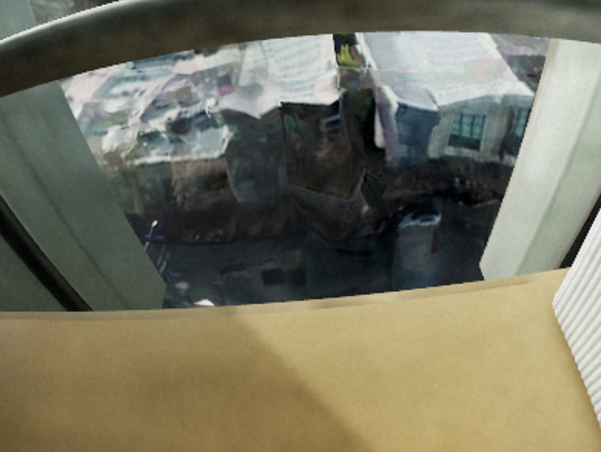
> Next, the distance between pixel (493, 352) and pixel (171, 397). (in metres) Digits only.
0.207
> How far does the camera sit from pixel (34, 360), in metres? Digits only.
0.258
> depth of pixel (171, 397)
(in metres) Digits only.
0.236
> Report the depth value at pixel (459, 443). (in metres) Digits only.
0.198
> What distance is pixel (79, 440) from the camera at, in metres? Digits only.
0.217
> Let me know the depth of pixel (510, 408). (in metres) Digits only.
0.206
